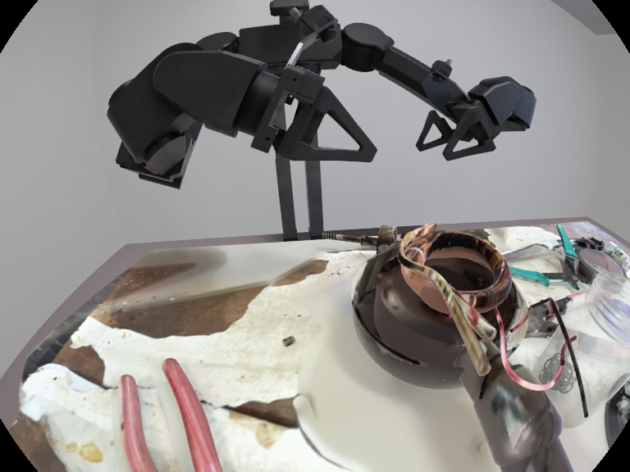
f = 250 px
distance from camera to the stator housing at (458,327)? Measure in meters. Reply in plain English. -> 0.118 m.
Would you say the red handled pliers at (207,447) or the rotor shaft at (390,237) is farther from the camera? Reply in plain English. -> Probably the rotor shaft.
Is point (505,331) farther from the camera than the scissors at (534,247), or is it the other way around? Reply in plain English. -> The scissors at (534,247) are more distant.
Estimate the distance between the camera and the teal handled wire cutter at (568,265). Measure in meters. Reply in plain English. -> The teal handled wire cutter at (568,265) sits about 0.230 m away.
